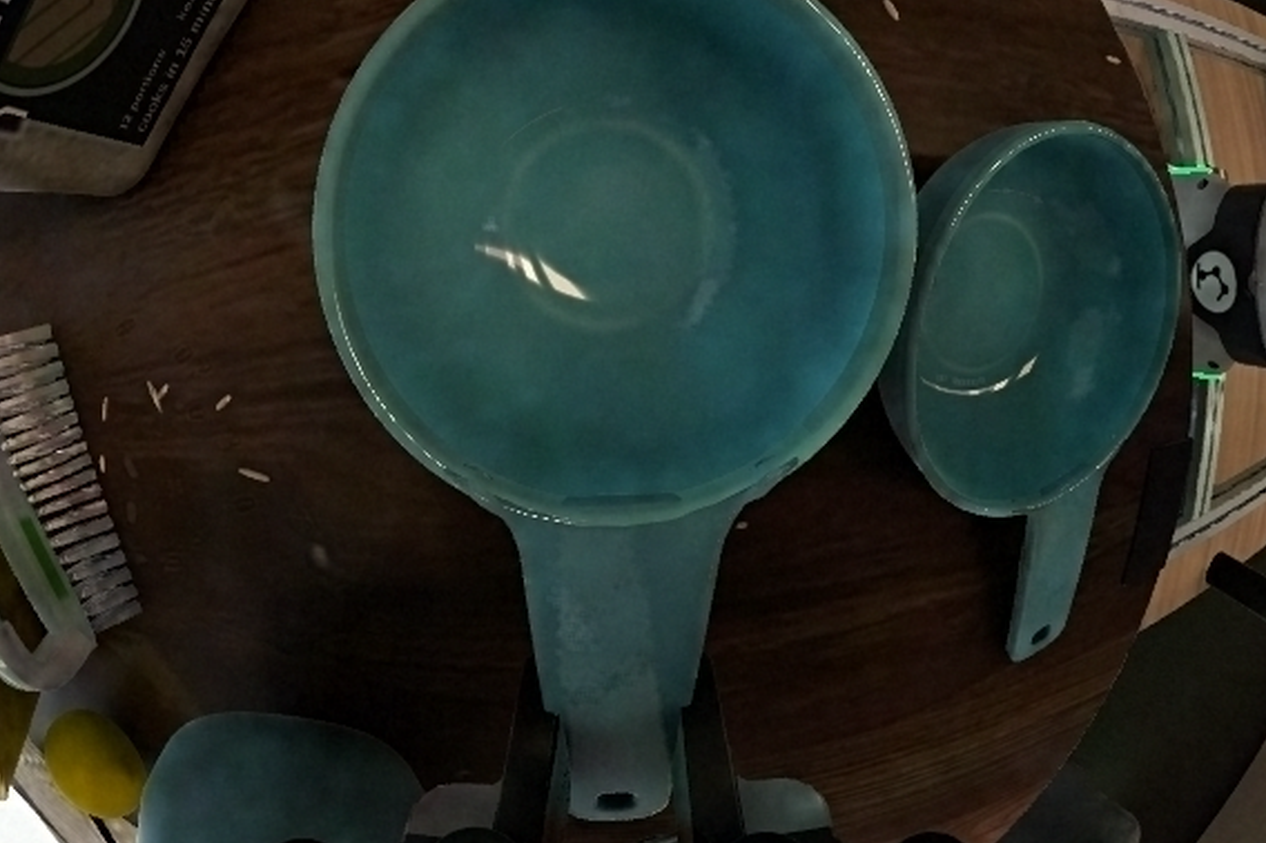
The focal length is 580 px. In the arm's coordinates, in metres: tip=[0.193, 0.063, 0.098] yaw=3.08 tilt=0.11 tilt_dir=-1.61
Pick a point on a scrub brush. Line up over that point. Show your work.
Scrub brush: pixel (45, 565)
Going straight down, the gripper lands at: (616, 583)
Gap right in the image ~ -0.168 m
Gap up in the image ~ -0.002 m
Image right, in the arm's axes = (cos(yaw), sin(yaw)) = (cos(3.08), sin(3.08)) = (-0.998, 0.062)
Image up, in the arm's axes = (-sin(yaw), cos(yaw)) = (-0.062, -0.998)
Move = gap right * image right + gap up * image up = -0.168 * (-0.998, 0.062) + (-0.002) * (-0.062, -0.998) = (0.168, -0.008) m
Target = tip + move = (0.193, 0.063) + (0.168, -0.008) = (0.361, 0.055) m
Length of the move = sqrt(0.168**2 + (-0.008)**2) = 0.168 m
Lined up already (within 0.02 m)? 0.168 >= 0.02, so no
